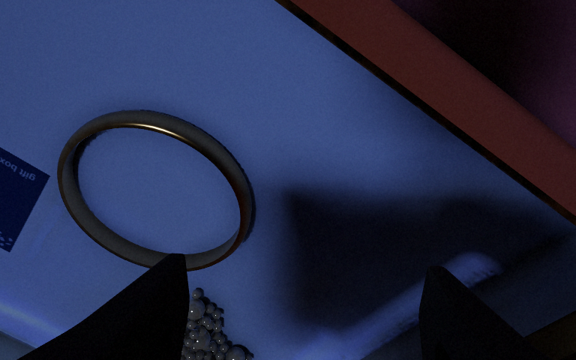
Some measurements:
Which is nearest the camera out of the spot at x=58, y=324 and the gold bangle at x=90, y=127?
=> gold bangle at x=90, y=127
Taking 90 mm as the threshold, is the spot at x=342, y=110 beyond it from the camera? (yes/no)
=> yes
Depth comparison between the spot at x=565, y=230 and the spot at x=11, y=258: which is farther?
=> spot at x=11, y=258
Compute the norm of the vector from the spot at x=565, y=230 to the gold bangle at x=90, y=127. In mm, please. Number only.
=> 150
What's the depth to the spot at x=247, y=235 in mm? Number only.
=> 193
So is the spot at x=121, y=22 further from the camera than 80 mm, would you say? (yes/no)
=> yes
